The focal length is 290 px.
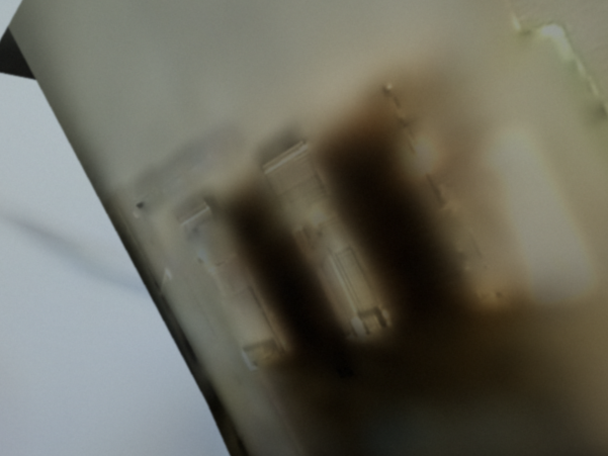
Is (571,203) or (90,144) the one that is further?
(90,144)

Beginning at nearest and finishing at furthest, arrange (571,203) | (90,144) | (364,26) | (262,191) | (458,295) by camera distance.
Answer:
(571,203)
(364,26)
(458,295)
(262,191)
(90,144)

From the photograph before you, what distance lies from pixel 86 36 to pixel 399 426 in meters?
2.137

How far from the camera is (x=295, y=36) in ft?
3.157

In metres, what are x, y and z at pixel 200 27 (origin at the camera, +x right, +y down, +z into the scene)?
(-0.383, -0.746, 1.089)

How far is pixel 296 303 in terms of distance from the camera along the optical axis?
3.907 ft

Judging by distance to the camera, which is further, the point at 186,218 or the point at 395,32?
the point at 186,218

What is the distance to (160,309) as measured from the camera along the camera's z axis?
153.1 cm

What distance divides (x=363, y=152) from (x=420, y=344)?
71.5cm

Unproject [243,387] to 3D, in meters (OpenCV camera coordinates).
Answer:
(-0.299, 0.796, 1.421)

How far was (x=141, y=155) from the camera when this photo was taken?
1.343 metres

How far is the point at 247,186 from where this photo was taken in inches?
45.68

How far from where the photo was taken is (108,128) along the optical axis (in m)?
1.385

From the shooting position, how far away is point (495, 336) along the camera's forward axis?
3.014 feet

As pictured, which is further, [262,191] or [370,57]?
[262,191]

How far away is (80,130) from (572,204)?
2020 mm

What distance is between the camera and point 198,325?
144.5 centimetres

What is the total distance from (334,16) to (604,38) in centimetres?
70.2

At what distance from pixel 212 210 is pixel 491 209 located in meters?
1.040

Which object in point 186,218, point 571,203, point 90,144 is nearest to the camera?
point 571,203

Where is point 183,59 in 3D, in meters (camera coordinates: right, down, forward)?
(-0.470, -0.662, 1.146)

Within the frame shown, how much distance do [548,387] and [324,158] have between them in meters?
1.048

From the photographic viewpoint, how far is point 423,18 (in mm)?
815
